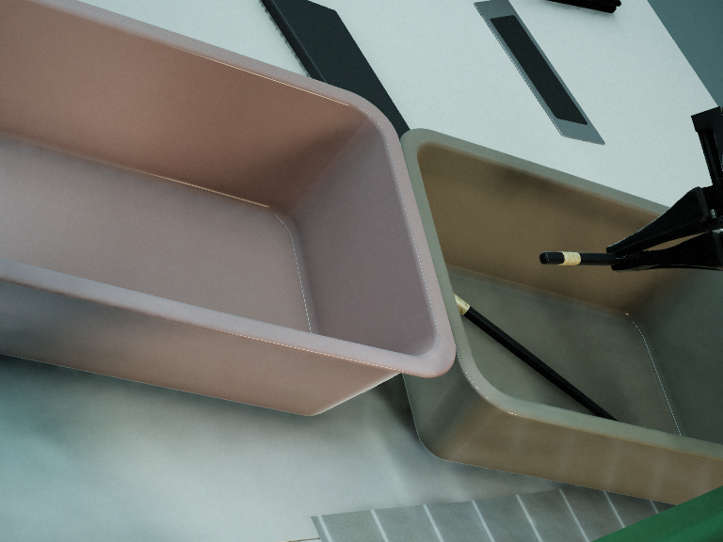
the black chopstick at x=599, y=257 distance from pixel x=698, y=193: 71 mm
measured distance pixel x=603, y=166 to pixel x=311, y=400: 504 mm
sensor-to-black chopstick at x=599, y=257 distance: 968 mm
